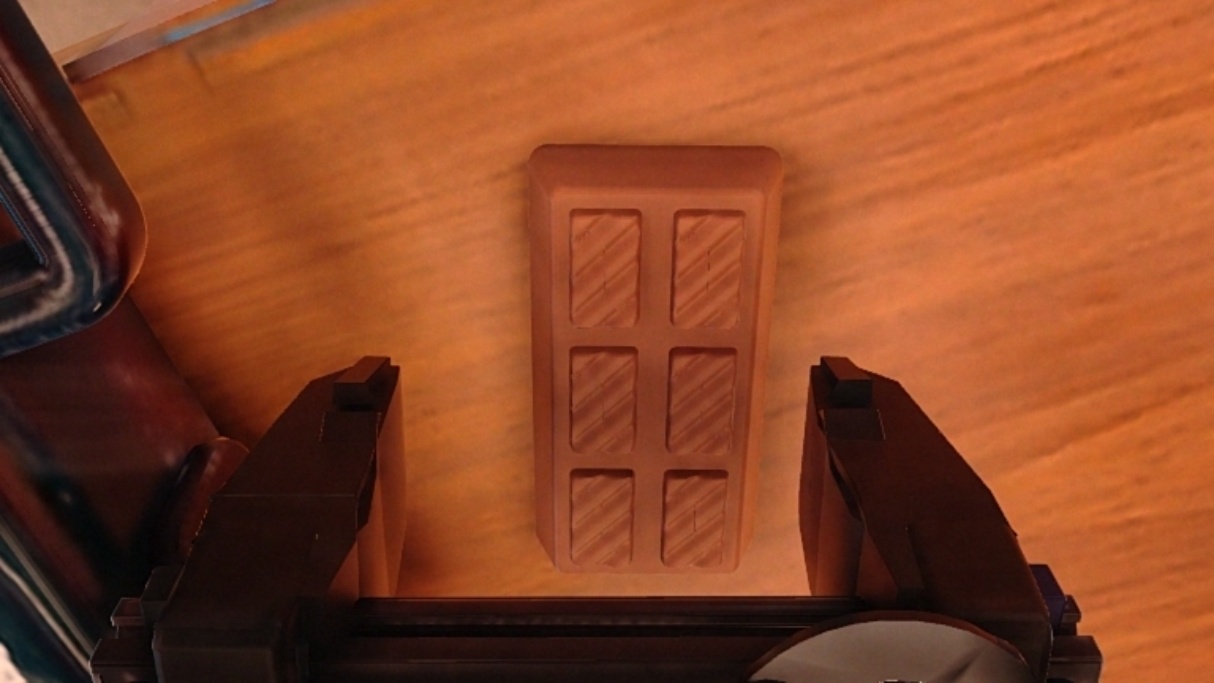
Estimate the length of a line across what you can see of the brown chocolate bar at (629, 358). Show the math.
Actual size ~ 3.4 cm
Endpoints: (531, 358), (767, 358)
Size in the image = 767 - 531 = 236 px
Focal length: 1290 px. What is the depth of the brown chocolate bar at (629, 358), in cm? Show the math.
Distance from the camera = focal length * actual size / size in the image = 1290 * 3.4 / 236 = 18.6 cm
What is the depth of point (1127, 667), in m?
0.22
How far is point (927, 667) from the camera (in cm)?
11.6
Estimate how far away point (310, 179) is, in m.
0.18
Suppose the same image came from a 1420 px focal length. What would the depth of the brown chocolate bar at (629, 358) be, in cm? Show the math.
Distance from the camera = focal length * actual size / size in the image = 1420 * 3.4 / 236 = 20.5 cm
